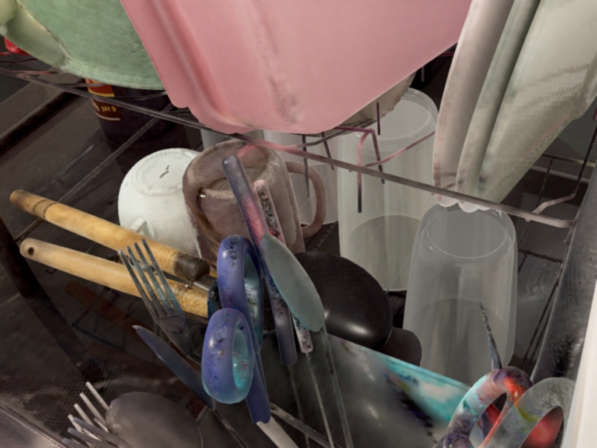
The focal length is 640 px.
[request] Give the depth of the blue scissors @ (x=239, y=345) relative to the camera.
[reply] 26cm
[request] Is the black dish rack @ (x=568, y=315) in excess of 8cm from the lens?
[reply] yes
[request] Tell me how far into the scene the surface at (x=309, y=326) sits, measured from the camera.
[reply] 29cm
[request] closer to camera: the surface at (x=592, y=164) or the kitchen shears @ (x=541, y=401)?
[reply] the kitchen shears @ (x=541, y=401)
